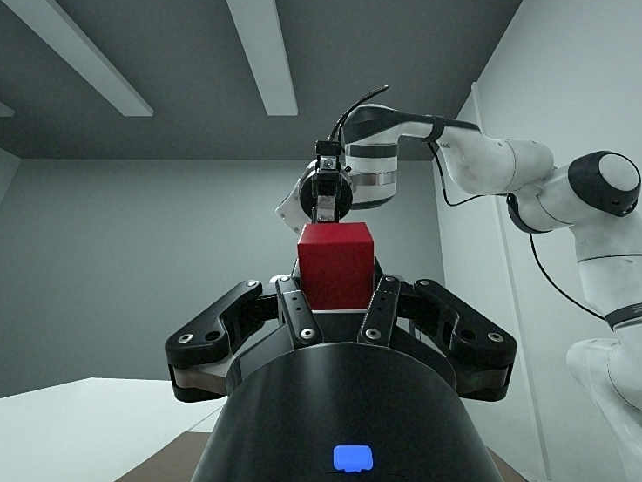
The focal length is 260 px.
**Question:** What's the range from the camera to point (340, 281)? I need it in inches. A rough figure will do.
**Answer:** 7in

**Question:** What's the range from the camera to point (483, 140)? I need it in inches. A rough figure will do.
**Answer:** 18in

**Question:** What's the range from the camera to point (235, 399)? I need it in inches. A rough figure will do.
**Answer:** 3in

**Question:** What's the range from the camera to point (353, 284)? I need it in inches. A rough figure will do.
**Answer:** 7in

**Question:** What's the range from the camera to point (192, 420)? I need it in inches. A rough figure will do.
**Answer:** 33in

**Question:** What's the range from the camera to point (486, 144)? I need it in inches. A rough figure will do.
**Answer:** 18in

